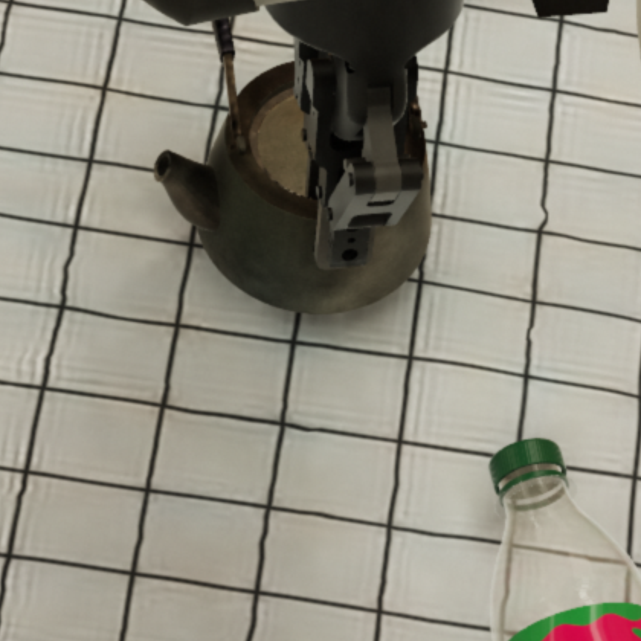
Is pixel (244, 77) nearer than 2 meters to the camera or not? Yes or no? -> yes
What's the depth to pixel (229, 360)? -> approximately 1.16 meters
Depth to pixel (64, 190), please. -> approximately 1.20 meters
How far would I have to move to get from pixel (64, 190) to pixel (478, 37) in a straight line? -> approximately 0.20 meters
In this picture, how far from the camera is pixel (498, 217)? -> approximately 1.21 meters
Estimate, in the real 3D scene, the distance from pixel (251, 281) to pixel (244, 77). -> approximately 0.13 meters
